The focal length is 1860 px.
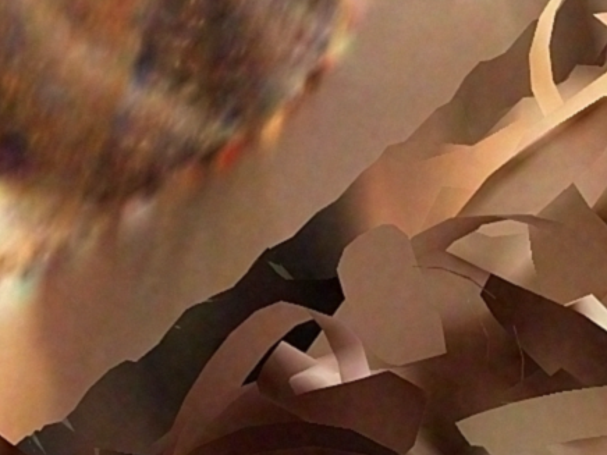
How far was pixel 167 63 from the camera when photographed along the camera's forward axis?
0.660 ft

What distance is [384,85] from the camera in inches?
9.85

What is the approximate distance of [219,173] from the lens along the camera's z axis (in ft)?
0.735

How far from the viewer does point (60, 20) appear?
18.1cm

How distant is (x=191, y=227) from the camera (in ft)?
0.742

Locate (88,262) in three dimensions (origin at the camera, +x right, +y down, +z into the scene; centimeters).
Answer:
(-2.4, 0.4, 21.0)

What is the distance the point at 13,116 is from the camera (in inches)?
7.22

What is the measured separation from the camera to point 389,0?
0.774ft

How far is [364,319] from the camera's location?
0.195m

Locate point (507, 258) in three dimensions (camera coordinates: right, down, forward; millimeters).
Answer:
(24, 4, 219)

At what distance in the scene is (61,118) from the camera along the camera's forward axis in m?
0.191
